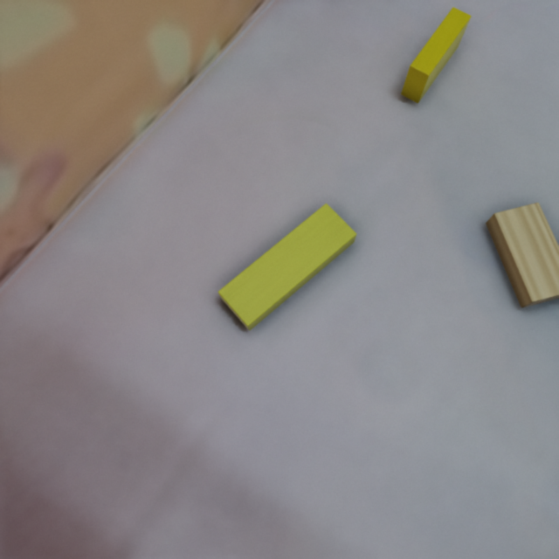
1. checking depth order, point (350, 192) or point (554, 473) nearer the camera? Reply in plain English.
Should be point (554, 473).
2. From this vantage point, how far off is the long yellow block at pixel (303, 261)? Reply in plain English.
Around 30.5 cm.
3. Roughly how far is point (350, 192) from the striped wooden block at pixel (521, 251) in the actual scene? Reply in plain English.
Roughly 11.2 cm.
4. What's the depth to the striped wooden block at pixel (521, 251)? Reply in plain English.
Somewhere near 30.3 cm.
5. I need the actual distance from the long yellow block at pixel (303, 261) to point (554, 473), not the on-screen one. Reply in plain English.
Somewhere around 18.6 cm.
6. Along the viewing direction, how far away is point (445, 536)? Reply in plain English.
That's 27.1 cm.
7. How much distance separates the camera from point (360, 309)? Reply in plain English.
Around 31.0 cm.
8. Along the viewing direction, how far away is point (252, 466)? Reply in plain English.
It's 28.4 cm away.
